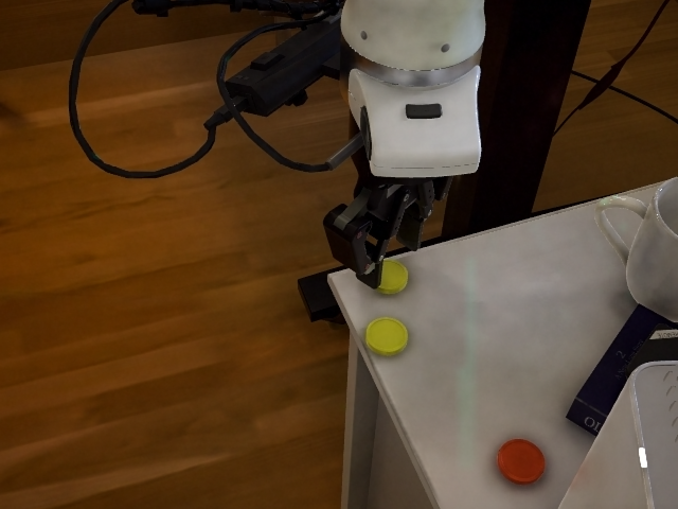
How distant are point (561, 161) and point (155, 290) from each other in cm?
86.8

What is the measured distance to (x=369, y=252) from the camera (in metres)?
0.60

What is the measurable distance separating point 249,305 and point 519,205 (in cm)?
49.7

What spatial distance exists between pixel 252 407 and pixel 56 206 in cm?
59.7

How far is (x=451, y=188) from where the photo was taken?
128.1cm

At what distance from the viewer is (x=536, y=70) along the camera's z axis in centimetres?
105.2

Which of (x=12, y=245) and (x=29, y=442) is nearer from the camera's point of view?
(x=29, y=442)

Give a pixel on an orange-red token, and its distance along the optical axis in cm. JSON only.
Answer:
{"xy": [521, 460], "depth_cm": 56.3}

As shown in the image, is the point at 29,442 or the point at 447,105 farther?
the point at 29,442

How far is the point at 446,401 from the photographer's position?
599 millimetres

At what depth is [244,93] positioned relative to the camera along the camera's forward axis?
52.8cm

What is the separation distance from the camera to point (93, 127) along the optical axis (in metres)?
1.72

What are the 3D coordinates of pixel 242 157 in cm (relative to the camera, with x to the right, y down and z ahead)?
(-20.0, -20.0, 166.8)

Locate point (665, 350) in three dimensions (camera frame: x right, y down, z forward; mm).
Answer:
(229, 67, 567)

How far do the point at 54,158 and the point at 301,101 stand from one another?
48.34 inches

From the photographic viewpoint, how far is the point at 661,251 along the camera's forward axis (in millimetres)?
593

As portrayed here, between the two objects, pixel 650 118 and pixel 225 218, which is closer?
pixel 225 218

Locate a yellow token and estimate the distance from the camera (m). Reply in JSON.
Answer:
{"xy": [385, 339], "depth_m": 0.626}

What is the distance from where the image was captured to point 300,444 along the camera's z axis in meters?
1.25
